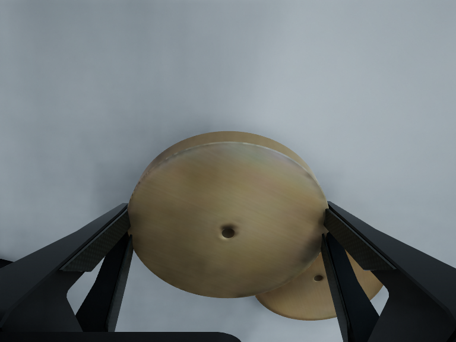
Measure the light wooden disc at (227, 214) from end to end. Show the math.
Real span ≈ 8.5 cm
Endpoints: (128, 214), (325, 214)
Span in pixels = 325 - 128 = 197 px
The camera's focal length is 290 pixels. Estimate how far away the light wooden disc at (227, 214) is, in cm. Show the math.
Depth = focal length * real span / span in pixels = 290 * 8.5 / 197 = 12.5 cm
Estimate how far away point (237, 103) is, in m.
0.150
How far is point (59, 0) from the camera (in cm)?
12.8
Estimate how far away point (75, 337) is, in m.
0.059
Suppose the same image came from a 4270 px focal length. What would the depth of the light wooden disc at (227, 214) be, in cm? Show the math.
Depth = focal length * real span / span in pixels = 4270 * 8.5 / 197 = 184.2 cm
